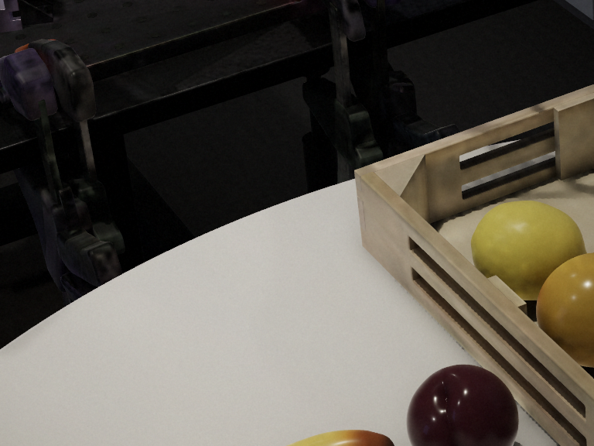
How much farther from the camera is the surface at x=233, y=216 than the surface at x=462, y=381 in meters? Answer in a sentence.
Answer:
From the camera, the surface at x=233, y=216 is more distant than the surface at x=462, y=381 by 1.588 m.
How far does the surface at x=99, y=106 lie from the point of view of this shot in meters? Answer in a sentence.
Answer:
The depth at the surface at x=99, y=106 is 1.273 m.
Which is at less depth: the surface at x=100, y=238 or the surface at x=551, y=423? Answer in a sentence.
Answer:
Out of the surface at x=100, y=238 and the surface at x=551, y=423, closest to the camera is the surface at x=551, y=423.
